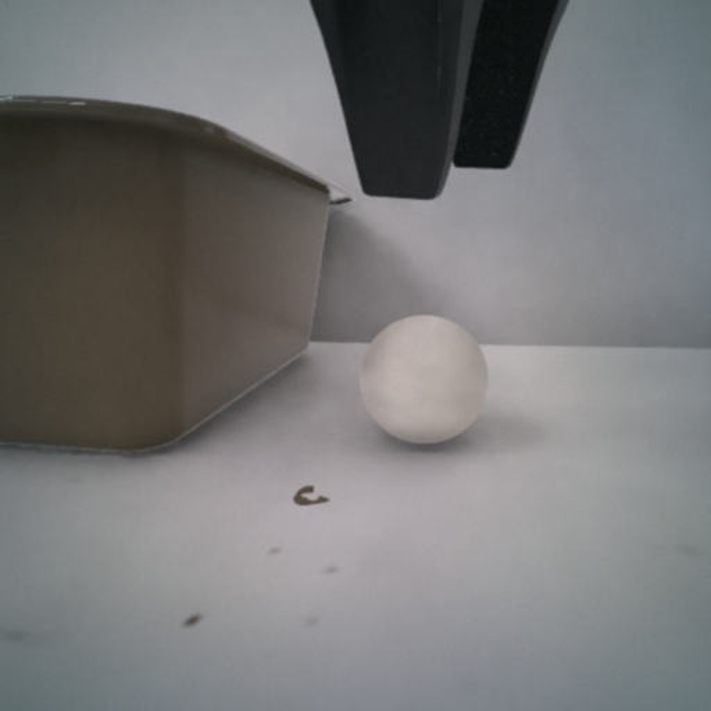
Q: What's the depth to the point at (510, 550) (centimeters)? Return JSON.
A: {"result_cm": 9.8}
Q: Give the depth of the point at (264, 514) relative to the camera. (Unit: centimeters) Return JSON.
A: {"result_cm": 11.4}
Q: From the camera's viewpoint, is the point at (682, 11) closer in than the point at (682, 515)? Return JSON.
A: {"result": false}
Q: How far is the point at (503, 399) from me, looking through this camera (centimeters)? Return JSON.
A: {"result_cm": 19.5}
